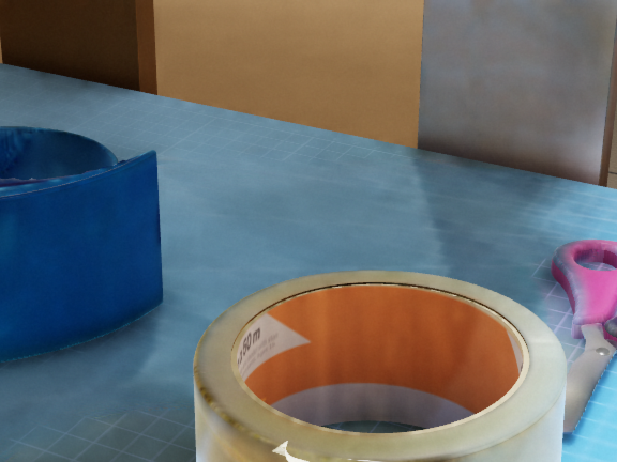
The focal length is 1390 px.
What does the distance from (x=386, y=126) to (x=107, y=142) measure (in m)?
0.187

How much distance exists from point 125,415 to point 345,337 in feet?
0.239

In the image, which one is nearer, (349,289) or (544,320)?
(349,289)

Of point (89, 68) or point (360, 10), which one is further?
point (360, 10)

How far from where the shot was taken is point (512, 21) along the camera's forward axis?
57.5 cm

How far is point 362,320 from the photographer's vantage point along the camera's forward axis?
40.7 cm

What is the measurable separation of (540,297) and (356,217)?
0.297 ft

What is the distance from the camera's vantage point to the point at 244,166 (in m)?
0.594

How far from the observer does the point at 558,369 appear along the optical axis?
0.359 m

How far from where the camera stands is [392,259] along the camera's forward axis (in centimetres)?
51.8

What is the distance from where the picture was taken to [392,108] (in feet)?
2.538

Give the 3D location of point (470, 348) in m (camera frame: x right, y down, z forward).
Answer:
(0.047, 0.034, 0.397)

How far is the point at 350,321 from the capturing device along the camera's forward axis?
40.7cm

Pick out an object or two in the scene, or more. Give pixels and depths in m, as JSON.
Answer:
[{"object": "pink scissors", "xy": [605, 294], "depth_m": 0.478}]

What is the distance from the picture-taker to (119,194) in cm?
45.0

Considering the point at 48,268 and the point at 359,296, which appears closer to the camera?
the point at 359,296

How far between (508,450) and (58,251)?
174mm

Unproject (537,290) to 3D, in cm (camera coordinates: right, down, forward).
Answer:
(8.2, 2.1, 49.7)
